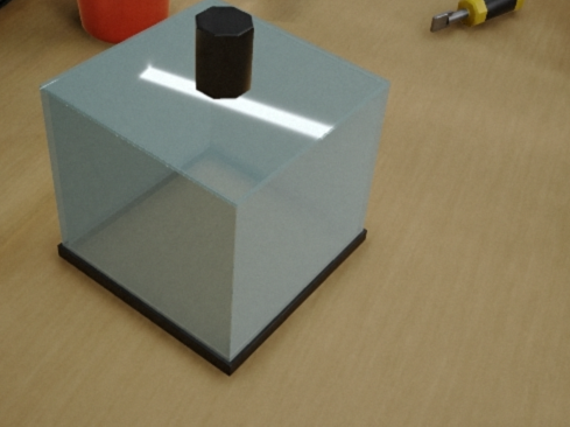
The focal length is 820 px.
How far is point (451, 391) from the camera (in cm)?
34.7
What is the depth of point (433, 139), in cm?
47.9
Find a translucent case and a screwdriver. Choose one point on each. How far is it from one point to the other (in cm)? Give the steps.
Translucent case: pixel (230, 186), depth: about 28.6 cm
Screwdriver: pixel (484, 11), depth: about 57.4 cm
Gap across the image: about 17.8 cm
Depth gap = 57.4 - 28.6 = 28.8 cm
Total distance = sqrt(gap across the image^2 + depth gap^2) = sqrt(17.8^2 + 28.8^2) = 33.9 cm
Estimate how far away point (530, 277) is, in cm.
40.3
